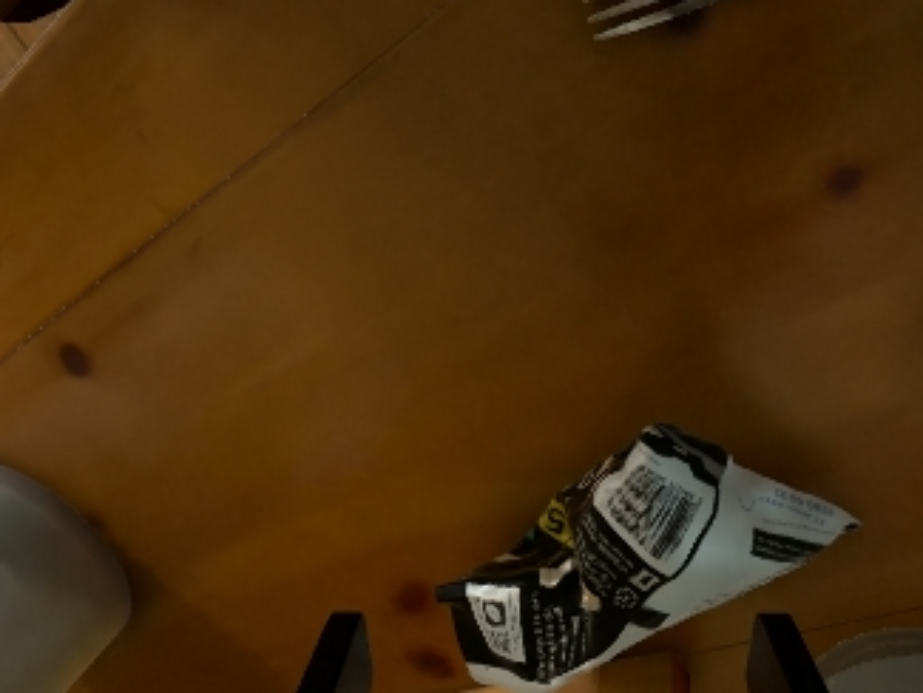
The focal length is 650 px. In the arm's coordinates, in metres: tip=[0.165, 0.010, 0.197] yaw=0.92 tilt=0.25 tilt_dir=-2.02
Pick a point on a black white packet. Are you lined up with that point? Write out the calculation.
Black white packet: at (731, 535)
Going straight down, the gripper lands at: (626, 370)
Gap right in the picture ~ 0.046 m
Gap up in the picture ~ -0.029 m
Picture right, in the arm's axes = (cos(yaw), sin(yaw)) = (cos(0.92), sin(0.92)) = (0.606, 0.796)
Picture up, in the arm's axes = (-sin(yaw), cos(yaw)) = (-0.796, 0.606)
Move = gap right * picture right + gap up * picture up = 0.046 * (0.606, 0.796) + (-0.029) * (-0.796, 0.606) = (0.051, 0.019) m
Goal = tip + move = (0.165, 0.010) + (0.051, 0.019) = (0.216, 0.029) m
Length of the move = sqrt(0.051**2 + 0.019**2) = 0.054 m
Lined up (within 0.02 m)? 0.054 >= 0.02, so no
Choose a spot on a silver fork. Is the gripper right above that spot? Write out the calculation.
Silver fork: at (700, 1)
Going straight down, the gripper lands at: (626, 370)
Gap right in the picture ~ 0.014 m
Gap up in the picture ~ 0.130 m
Picture right, in the arm's axes = (cos(yaw), sin(yaw)) = (cos(0.92), sin(0.92)) = (0.606, 0.796)
Picture up, in the arm's axes = (-sin(yaw), cos(yaw)) = (-0.796, 0.606)
Move = gap right * picture right + gap up * picture up = 0.014 * (0.606, 0.796) + 0.130 * (-0.796, 0.606) = (-0.095, 0.090) m
Goal = tip + move = (0.165, 0.010) + (-0.095, 0.090) = (0.070, 0.100) m
Length of the move = sqrt((-0.095)**2 + 0.090**2) = 0.131 m
Lined up (within 0.02 m)? 0.131 >= 0.02, so no
